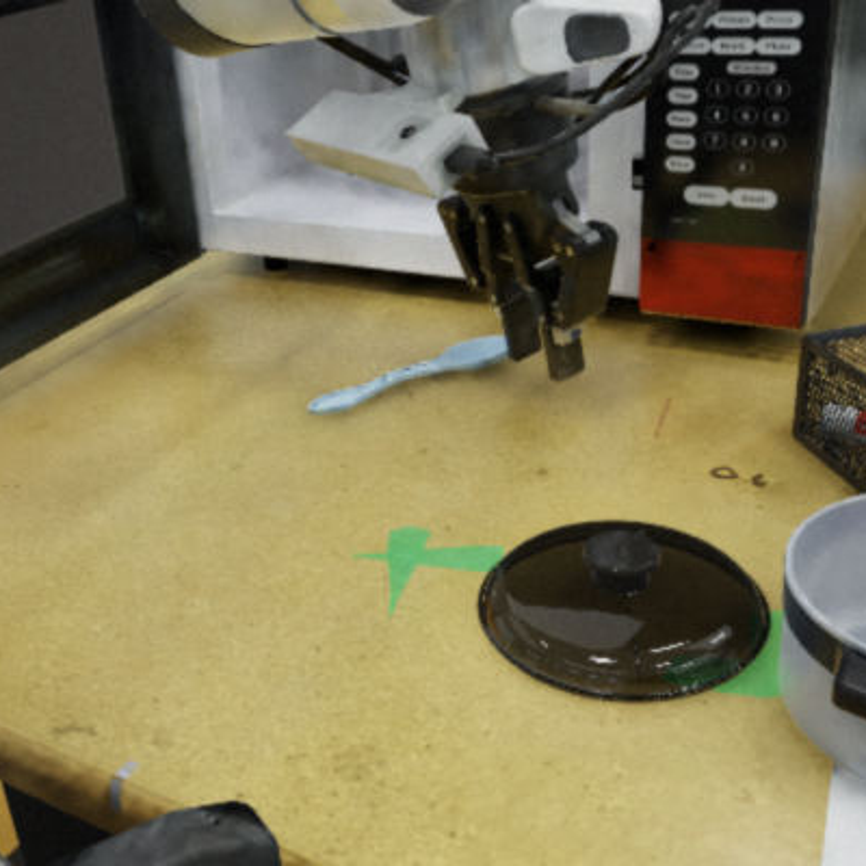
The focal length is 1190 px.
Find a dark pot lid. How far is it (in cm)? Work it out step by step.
Location: (685, 596)
Edge pixels: (478, 611), (770, 611)
Apparent size = 770 - 478 = 292 px
True size ~ 12.2 cm
Distance = focal length * true size / apparent size = 1190 * 12.2 / 292 = 49.7 cm
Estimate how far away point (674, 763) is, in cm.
44.0
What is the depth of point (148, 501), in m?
0.648
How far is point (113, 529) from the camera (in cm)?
62.5
